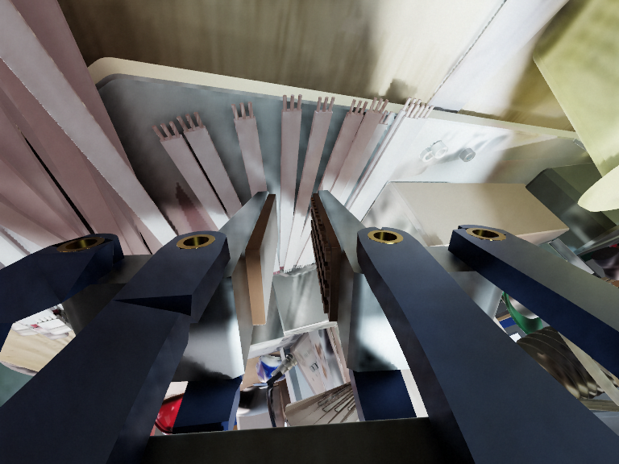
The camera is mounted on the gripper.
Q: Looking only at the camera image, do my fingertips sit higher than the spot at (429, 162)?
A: No.
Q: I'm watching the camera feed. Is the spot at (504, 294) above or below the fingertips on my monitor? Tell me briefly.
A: In the image, the spot at (504, 294) is below the fingertips.
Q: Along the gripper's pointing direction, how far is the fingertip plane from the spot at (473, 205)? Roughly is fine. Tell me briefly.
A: 1 inch in the pointing direction.
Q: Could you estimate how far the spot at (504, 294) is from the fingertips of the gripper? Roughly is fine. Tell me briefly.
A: Around 11 inches to the spot at (504, 294).
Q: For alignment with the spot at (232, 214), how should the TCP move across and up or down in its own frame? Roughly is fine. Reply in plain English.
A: 1 inch left and 0 inches up to line up with the spot at (232, 214).
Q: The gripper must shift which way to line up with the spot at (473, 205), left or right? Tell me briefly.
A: Looks like right.
